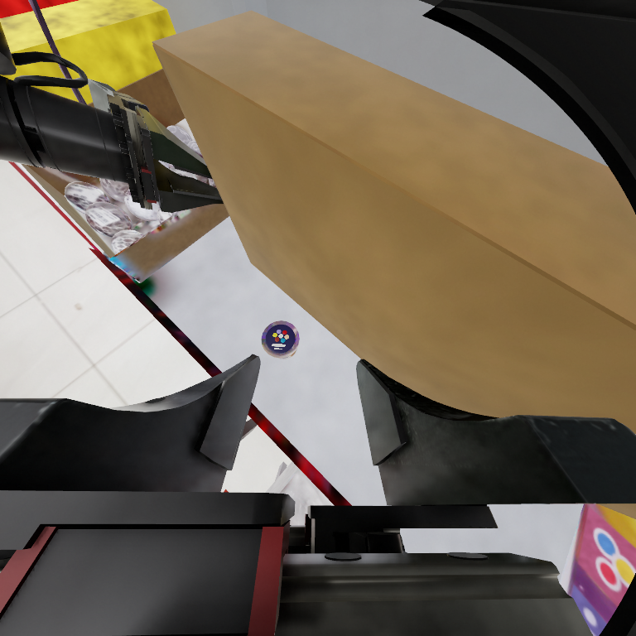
The distance between the lens and the spot at pixel [139, 404] is 6.5 cm.
Of the spot at pixel [109, 603] and the spot at pixel [429, 270], the shallower in depth is the spot at pixel [109, 603].
The spot at pixel [206, 551] appears at a camera distance of 2.4 cm.
Of the spot at pixel [5, 520] and the spot at pixel [402, 251], nearest the camera position is the spot at pixel [5, 520].
